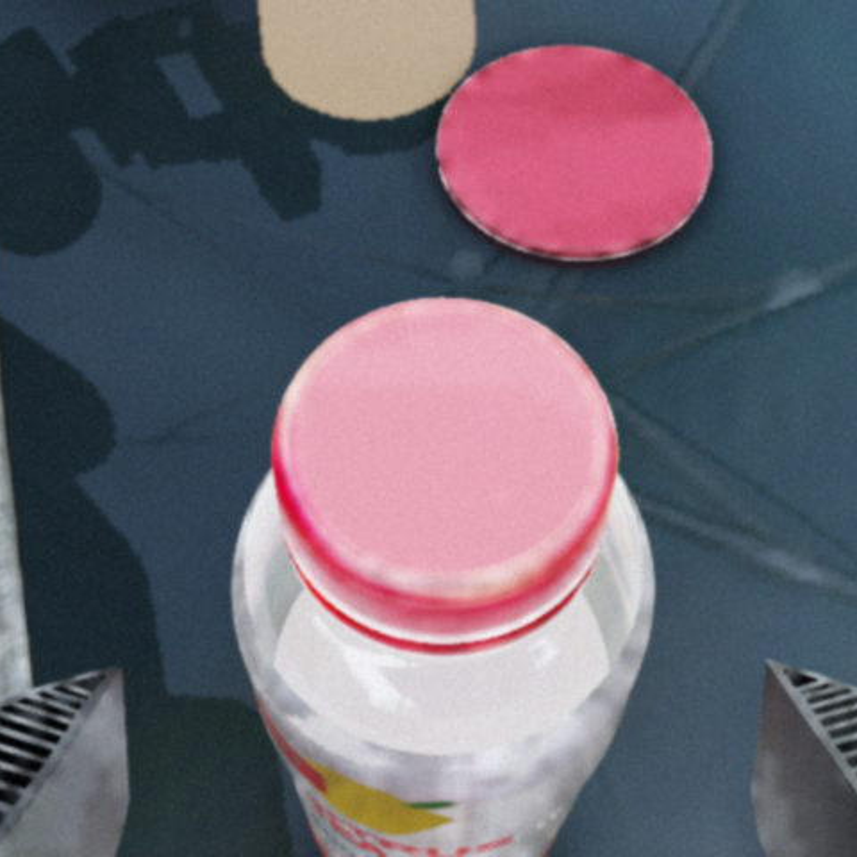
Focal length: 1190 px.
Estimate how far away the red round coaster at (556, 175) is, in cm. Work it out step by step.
Actual size ≈ 8.7 cm
Edges: (437, 152), (712, 152)
Size in the image = 712 − 437 = 275 px
Distance = focal length × actual size ÷ size in the image = 1190 × 8.7 ÷ 275 = 37.6 cm
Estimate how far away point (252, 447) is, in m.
0.328
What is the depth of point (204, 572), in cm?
31.0
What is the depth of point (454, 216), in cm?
36.8
